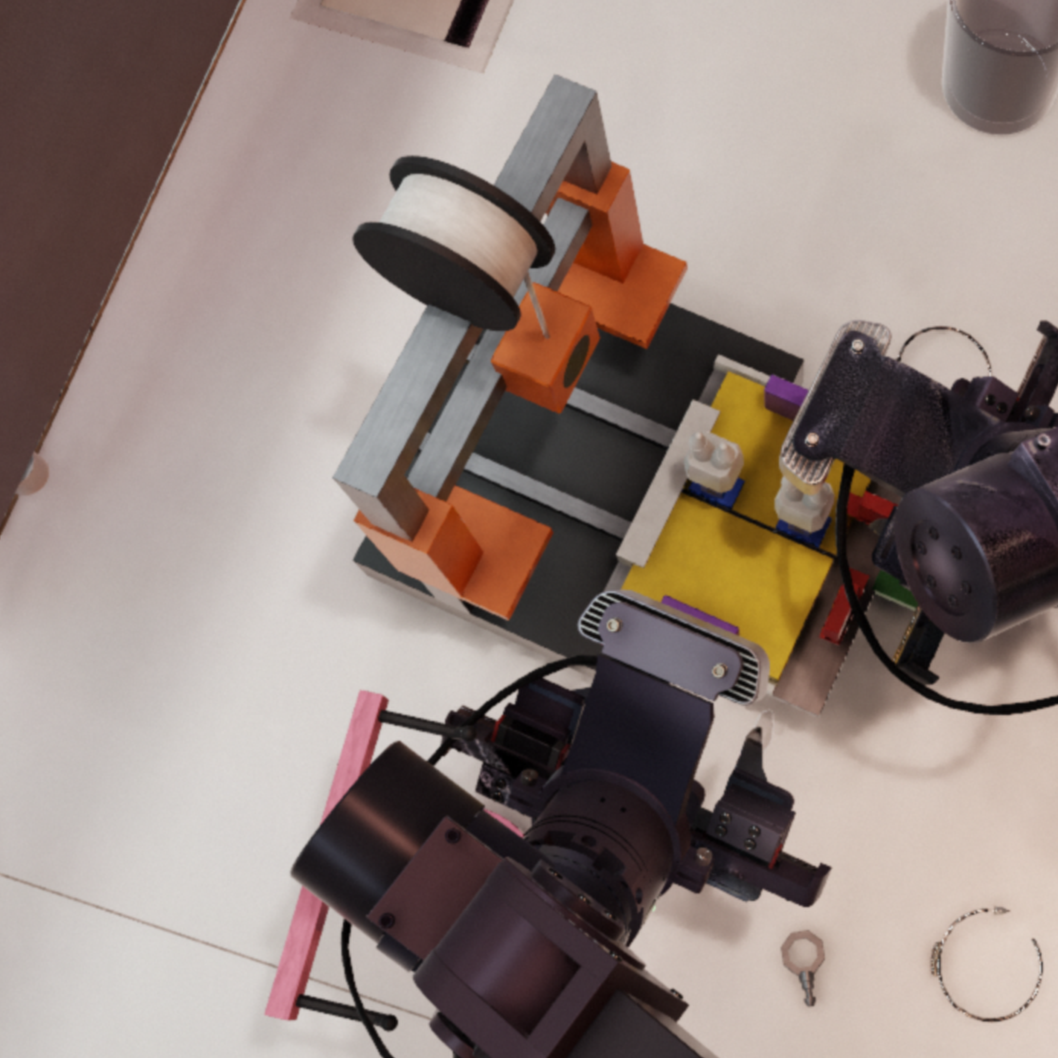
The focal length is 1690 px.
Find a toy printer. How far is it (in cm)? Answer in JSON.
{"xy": [558, 342], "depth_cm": 74.1}
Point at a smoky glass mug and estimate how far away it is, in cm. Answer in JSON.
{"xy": [1017, 20], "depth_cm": 96.2}
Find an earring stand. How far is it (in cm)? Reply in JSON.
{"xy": [293, 984], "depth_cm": 66.2}
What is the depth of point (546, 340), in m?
0.741
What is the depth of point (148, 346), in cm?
93.3
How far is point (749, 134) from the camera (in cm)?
96.7
